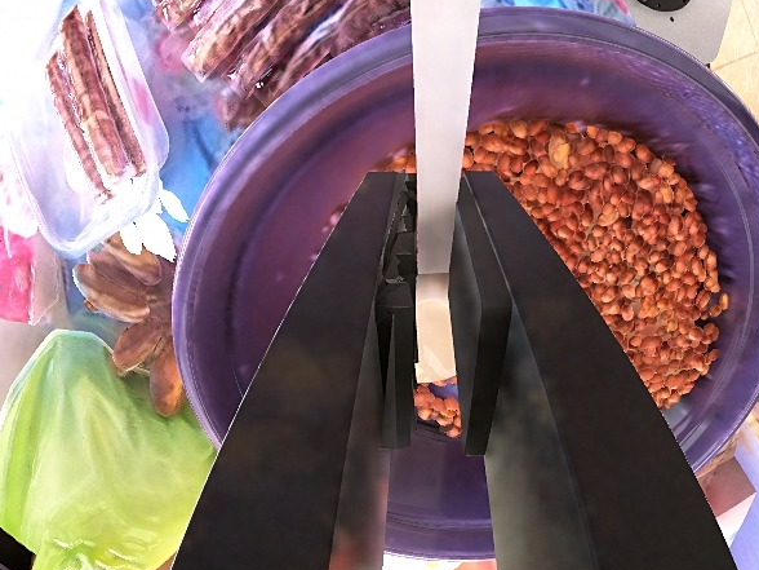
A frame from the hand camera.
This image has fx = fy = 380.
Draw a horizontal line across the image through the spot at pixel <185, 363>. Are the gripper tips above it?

Yes.

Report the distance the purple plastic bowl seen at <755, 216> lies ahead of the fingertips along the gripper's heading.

Roughly 5.9 cm.

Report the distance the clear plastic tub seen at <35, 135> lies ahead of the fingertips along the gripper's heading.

Roughly 11.9 cm.

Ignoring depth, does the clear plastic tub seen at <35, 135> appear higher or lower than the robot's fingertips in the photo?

In the photo, the clear plastic tub seen at <35, 135> appears higher than the robot's fingertips.

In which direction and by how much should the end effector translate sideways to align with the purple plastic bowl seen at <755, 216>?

Something like 16.9 cm to the right.

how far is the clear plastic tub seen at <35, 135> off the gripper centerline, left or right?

29.3 cm to the left, approximately.

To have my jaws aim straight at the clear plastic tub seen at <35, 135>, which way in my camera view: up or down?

Up.

